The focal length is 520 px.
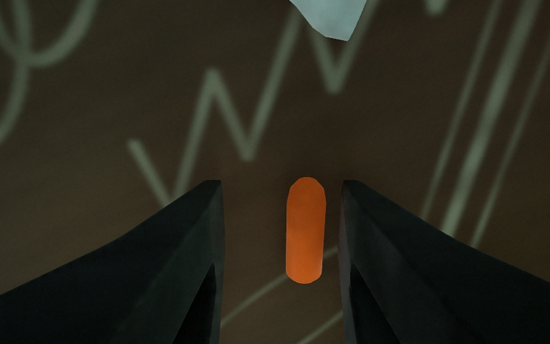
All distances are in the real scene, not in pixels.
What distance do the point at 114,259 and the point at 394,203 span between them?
1.49 inches

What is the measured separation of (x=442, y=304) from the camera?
0.131 feet

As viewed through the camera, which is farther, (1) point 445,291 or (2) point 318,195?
(2) point 318,195

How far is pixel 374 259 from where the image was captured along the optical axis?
2.42 inches

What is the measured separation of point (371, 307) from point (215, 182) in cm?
3.1

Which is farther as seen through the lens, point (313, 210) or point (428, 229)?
point (313, 210)

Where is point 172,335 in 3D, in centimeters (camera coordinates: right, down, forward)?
(-1.0, 1.6, 5.2)

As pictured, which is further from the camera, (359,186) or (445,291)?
(359,186)

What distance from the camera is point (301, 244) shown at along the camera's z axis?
8.8 centimetres

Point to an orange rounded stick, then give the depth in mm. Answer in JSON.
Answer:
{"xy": [311, 241], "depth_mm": 88}

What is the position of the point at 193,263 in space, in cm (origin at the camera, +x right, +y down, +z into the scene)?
(-1.0, 1.1, 6.1)

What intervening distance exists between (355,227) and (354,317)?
0.01 meters

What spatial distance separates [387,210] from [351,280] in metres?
0.02

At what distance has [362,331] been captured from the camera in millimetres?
74

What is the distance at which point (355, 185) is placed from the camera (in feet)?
0.27

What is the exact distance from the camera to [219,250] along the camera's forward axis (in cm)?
8.4

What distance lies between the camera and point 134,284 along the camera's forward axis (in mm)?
43

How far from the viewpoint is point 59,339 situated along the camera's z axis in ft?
0.11
